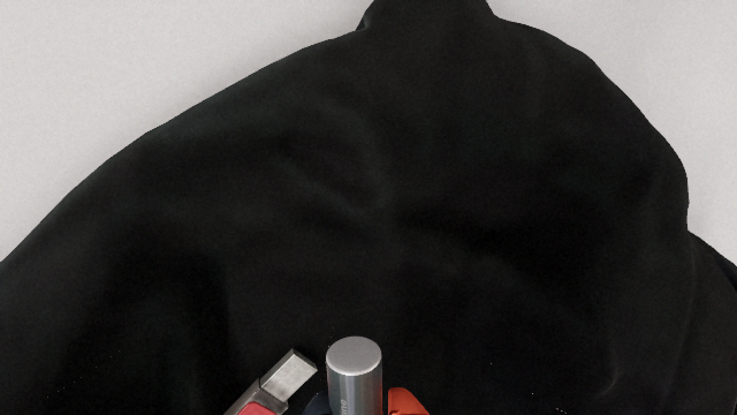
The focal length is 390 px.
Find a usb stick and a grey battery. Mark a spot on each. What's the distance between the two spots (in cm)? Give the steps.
Usb stick: pixel (289, 371), depth ≈ 14.0 cm
Grey battery: pixel (344, 384), depth ≈ 9.1 cm
Difference across the image ≈ 2.9 cm
Depth difference = 14.0 - 9.1 = 4.9 cm
Straight-line distance = √(difference across the image² + depth difference²) = √(2.9² + 4.9²) = 5.7 cm
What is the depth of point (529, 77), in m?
0.103
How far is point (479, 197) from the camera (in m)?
0.131
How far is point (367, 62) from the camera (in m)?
0.100
